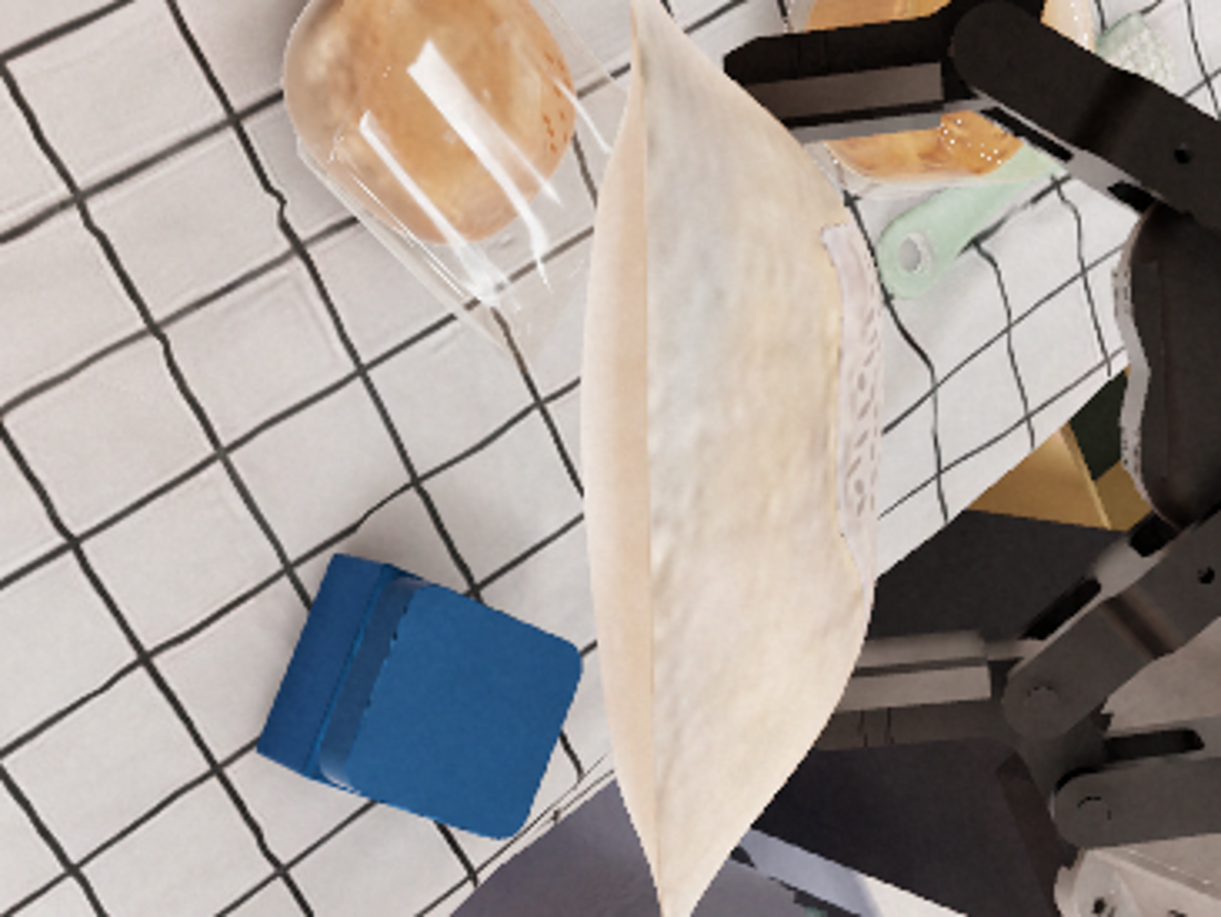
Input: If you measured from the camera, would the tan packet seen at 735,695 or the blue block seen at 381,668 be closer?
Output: The tan packet
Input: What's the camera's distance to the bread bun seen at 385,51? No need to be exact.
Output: 43 centimeters
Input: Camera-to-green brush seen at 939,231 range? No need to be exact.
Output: 60 centimeters
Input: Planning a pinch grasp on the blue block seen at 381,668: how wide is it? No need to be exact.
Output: 8 centimeters
